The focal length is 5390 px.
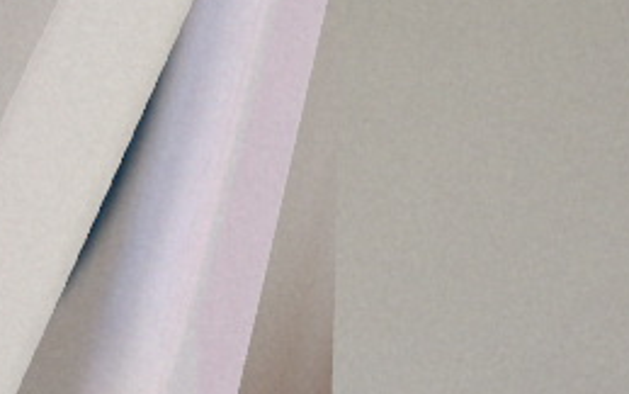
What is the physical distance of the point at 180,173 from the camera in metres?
0.487

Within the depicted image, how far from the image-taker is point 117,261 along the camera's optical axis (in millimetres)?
480

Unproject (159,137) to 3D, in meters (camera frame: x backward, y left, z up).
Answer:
(-0.491, 0.014, 0.005)

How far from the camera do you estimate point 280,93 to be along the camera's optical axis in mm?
523

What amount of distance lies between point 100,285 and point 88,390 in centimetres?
1.2

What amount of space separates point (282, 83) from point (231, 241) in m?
0.028

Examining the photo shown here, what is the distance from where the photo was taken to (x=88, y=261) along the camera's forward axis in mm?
480

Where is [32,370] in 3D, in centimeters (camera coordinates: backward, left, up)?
(-47.2, 2.5, -1.5)

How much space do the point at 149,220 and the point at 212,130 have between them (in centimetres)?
1.2

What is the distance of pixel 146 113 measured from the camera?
493 millimetres

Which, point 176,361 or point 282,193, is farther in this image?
point 282,193

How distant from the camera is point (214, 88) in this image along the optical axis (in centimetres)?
49.5

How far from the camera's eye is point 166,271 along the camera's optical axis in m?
0.479

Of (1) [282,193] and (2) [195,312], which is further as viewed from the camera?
(1) [282,193]

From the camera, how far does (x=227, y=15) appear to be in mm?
501

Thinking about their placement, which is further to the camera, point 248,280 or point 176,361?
point 248,280

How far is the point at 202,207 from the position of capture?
48.4cm

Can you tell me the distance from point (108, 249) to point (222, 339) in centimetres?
2.4

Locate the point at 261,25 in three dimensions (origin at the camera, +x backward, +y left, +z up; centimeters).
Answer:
(-50.4, 0.5, 1.6)

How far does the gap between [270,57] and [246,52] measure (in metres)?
0.015
